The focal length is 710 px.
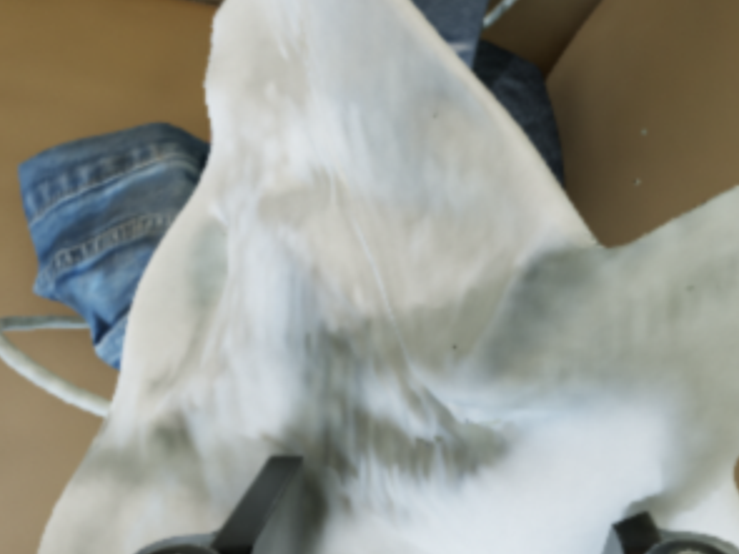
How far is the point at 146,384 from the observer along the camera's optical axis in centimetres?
14.6

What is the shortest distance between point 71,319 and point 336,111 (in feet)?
1.038

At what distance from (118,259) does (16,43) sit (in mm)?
238

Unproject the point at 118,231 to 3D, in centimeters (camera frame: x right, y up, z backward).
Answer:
(-12.3, 2.2, -38.1)

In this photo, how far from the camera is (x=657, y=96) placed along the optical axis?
424 millimetres

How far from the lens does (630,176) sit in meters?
0.440

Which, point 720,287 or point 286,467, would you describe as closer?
point 720,287

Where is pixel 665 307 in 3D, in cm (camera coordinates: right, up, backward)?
(3.3, -0.3, -7.5)

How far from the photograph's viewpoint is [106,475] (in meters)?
0.138

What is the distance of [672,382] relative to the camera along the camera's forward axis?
0.082m

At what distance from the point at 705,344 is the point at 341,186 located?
3.22 inches

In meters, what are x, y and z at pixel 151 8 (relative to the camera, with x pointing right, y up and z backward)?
(-0.156, 0.198, -0.558)

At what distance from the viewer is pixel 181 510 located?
133mm

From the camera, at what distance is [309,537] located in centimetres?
12.8

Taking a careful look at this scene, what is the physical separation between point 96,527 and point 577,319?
9.9 centimetres

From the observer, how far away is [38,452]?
43.0 centimetres

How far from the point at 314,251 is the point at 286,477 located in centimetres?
4.0

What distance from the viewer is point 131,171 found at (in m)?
0.405

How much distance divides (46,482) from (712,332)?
1.392 feet
